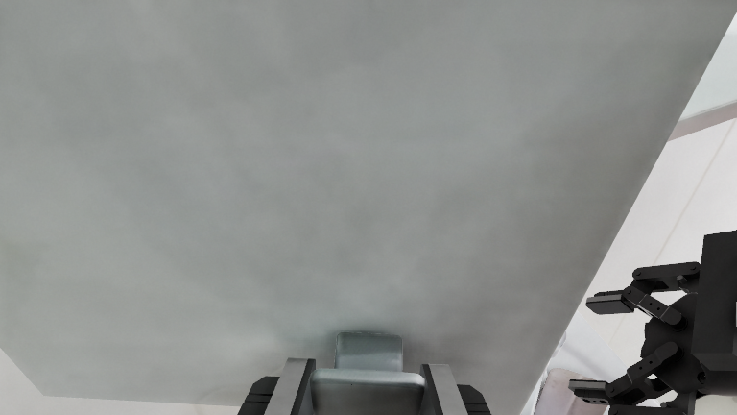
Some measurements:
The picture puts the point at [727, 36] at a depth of 320 millimeters.
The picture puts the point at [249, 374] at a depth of 171 millimeters.
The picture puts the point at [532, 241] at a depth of 120 millimeters.
